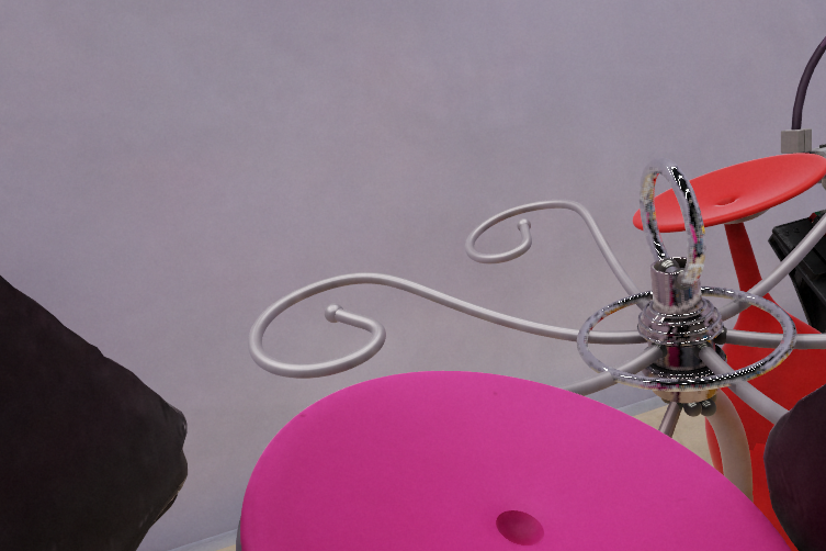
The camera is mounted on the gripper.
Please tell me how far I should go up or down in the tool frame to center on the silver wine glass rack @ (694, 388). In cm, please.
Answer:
Down 1.3 centimeters.
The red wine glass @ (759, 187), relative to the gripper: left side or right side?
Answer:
Right.
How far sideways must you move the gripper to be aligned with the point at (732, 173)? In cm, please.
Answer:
Right 11.9 centimeters.
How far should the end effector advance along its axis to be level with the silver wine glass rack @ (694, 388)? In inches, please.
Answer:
Roughly 1.8 inches.
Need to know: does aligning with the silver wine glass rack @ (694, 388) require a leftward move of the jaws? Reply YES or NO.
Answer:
NO.
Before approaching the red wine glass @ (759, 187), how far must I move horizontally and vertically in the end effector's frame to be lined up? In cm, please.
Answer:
Right 11.9 centimeters; up 3.4 centimeters.
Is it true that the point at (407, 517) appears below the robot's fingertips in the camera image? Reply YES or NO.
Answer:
YES.
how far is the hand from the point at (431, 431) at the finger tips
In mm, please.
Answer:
Roughly 11 millimeters.
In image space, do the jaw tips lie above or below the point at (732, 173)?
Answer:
Below.
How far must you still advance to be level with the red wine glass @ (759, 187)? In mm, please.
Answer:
Roughly 153 millimeters.
